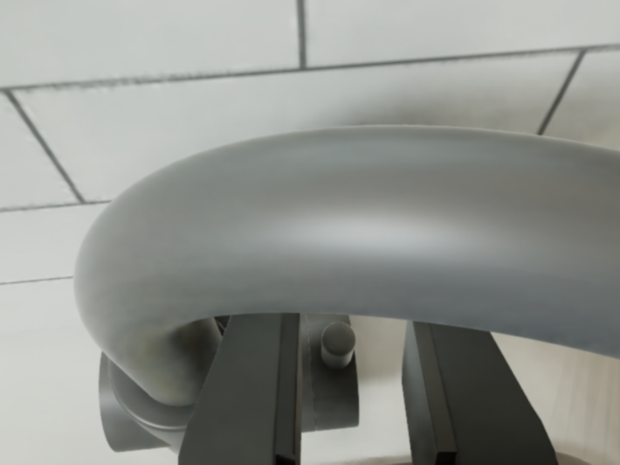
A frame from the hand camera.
i need the depth for the spot at pixel (325,45)
Tell me briefly.
Estimated at 0.098 metres.

Does the spot at pixel (19,27) appear on the right-hand side relative to the gripper?
no

Along the approach axis only, how far from the fingertips to the tap lever? Answer in a sentence.
I'd say 0.006 metres.

how far in front of the tool tip is the spot at pixel (19,27), along the approach
Tell me briefly.
Roughly 0.006 metres ahead of the tips.

